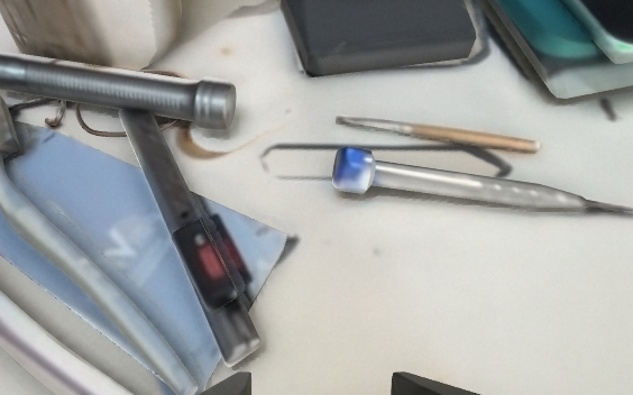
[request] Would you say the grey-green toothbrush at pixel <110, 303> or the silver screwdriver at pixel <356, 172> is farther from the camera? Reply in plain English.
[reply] My answer is the silver screwdriver.
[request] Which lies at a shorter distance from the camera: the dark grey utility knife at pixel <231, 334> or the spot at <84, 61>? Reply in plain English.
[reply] The dark grey utility knife at pixel <231, 334> is closer.
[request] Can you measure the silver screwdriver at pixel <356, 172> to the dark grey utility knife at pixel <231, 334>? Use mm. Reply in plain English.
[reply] Straight line: 76 millimetres.
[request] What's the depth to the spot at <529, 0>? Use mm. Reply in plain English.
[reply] About 241 millimetres from the camera.
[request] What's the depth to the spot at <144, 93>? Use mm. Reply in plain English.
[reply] Roughly 206 millimetres.
